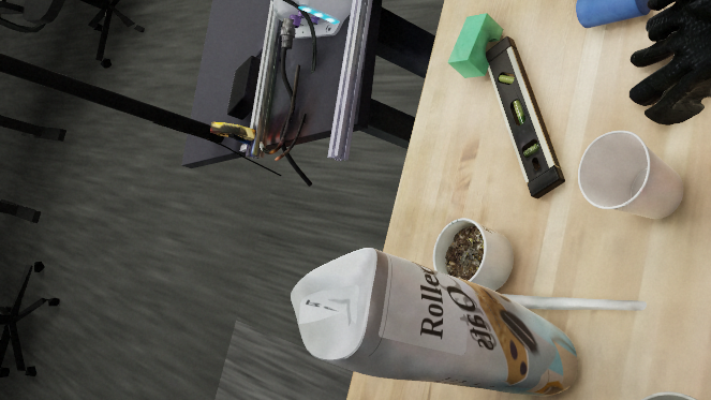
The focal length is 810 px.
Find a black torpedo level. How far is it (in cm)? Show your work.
Location: (529, 156)
Endpoints: (506, 123), (540, 111)
Size in pixels = √((540 - 506)² + (123 - 111)²) = 36 px
Real size ≈ 4.5 cm
Depth = focal length · real size / size in pixels = 810 · 4.5 / 36 = 101.2 cm
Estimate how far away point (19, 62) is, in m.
1.374
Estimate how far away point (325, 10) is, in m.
1.440
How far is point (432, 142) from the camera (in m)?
1.102
